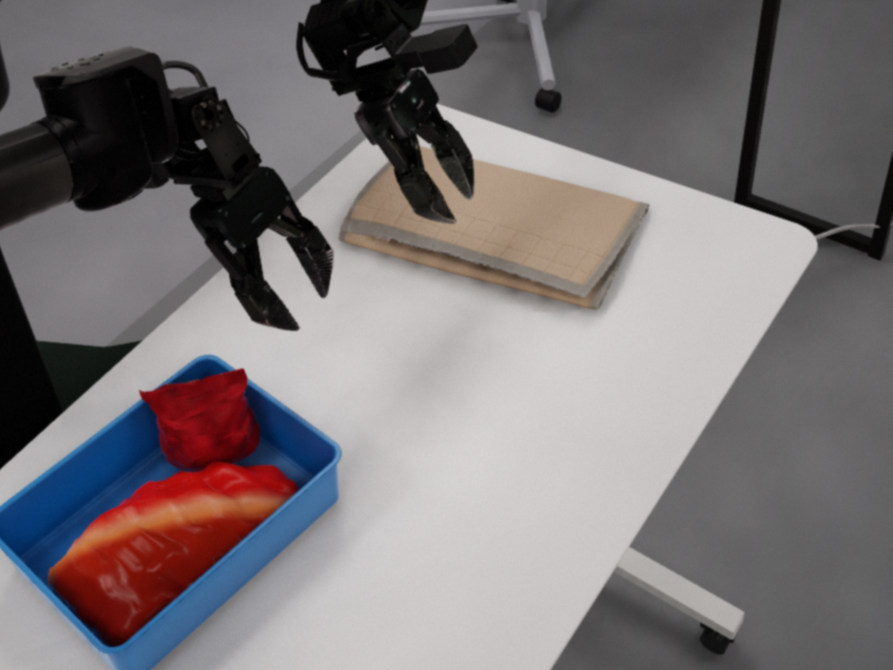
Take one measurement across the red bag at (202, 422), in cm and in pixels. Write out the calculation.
True size ~ 9.8 cm
Endpoints: (159, 433), (252, 411)
Size in the image = sqrt((252 - 159)**2 + (433 - 411)**2) = 96 px
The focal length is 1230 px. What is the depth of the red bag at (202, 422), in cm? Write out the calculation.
Depth = focal length * true size / size in the image = 1230 * 9.8 / 96 = 125.6 cm
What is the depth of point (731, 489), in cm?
214.2
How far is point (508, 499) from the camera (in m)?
1.214
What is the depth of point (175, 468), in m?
1.283
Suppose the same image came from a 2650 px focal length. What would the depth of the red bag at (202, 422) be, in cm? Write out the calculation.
Depth = focal length * true size / size in the image = 2650 * 9.8 / 96 = 270.5 cm
